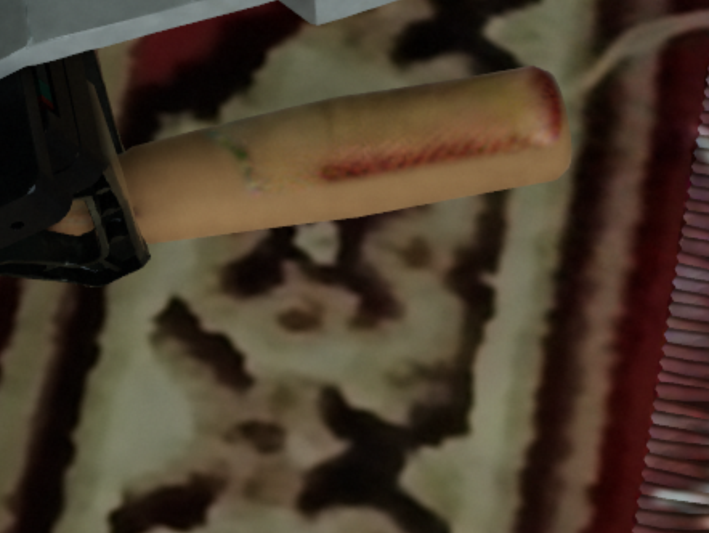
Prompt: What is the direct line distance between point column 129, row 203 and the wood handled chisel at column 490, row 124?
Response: Around 83 millimetres

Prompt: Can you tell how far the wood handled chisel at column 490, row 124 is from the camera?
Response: Around 627 millimetres

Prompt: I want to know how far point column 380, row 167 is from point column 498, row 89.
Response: Around 31 millimetres

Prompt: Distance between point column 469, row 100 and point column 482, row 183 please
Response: Around 18 millimetres

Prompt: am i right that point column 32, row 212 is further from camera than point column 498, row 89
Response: No

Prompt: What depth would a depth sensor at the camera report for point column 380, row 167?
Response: Around 624 millimetres

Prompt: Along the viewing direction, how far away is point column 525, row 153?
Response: Around 629 millimetres

